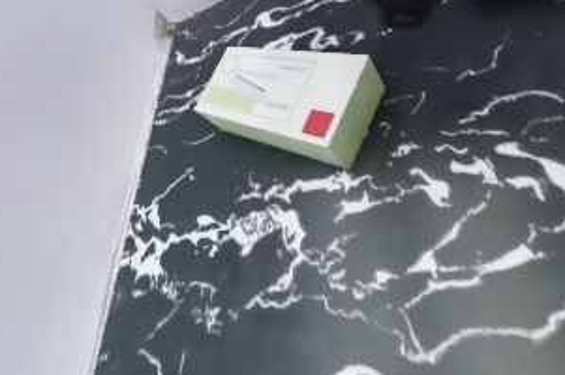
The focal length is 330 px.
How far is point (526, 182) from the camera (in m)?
0.14
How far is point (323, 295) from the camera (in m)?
0.16
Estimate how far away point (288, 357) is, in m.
0.16
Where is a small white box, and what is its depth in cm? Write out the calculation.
Position in the image: (280, 83)
Edge pixels: (274, 146), (304, 50)
Apparent span = sqrt((304 - 274)**2 + (146 - 50)**2) = 101 px
Physical span ~ 6.0 cm
Distance from the camera = focal length * physical span / apparent span = 330 * 6.0 / 101 = 19.6 cm
